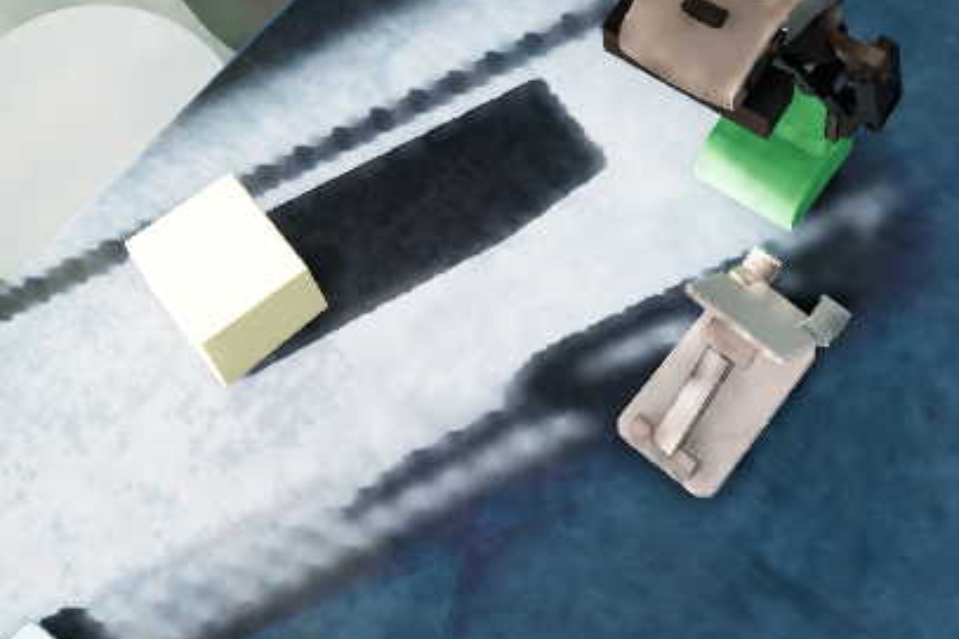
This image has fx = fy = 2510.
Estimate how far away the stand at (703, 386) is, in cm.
138.6
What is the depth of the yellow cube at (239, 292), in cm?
143.0
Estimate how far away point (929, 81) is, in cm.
145.5
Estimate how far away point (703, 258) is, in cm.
142.8
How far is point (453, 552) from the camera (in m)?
1.385
